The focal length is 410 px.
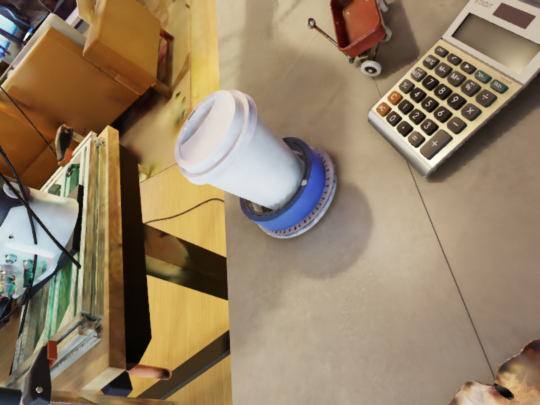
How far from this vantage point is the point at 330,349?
33.3 centimetres

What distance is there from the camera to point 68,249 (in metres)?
0.723

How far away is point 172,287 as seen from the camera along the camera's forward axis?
1.805 m

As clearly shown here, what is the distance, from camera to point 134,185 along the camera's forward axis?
0.931m

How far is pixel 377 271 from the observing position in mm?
335

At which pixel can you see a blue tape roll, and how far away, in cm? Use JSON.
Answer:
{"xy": [273, 221], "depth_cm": 39.6}

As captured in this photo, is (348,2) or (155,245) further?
(155,245)

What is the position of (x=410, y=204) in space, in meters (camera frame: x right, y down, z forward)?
(0.116, 0.001, 0.341)

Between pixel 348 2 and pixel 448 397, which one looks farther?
pixel 348 2

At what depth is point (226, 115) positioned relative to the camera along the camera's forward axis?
0.343 metres

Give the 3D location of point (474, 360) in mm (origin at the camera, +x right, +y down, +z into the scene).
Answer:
(131, 101, 264)

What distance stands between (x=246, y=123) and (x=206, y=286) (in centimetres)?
69.6

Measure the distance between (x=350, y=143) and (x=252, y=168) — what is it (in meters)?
0.116

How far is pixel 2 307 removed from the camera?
708 millimetres

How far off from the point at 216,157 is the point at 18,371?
0.609 metres

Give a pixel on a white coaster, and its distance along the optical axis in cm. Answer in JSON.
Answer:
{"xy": [325, 198], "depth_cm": 39.4}

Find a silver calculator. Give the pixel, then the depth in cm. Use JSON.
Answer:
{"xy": [496, 35], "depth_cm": 32.8}

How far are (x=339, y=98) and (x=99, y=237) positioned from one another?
0.520 m

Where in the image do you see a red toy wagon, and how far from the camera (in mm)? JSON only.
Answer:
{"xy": [365, 29], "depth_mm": 431}

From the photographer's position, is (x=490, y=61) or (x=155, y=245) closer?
(x=490, y=61)

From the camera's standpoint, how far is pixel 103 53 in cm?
236.8
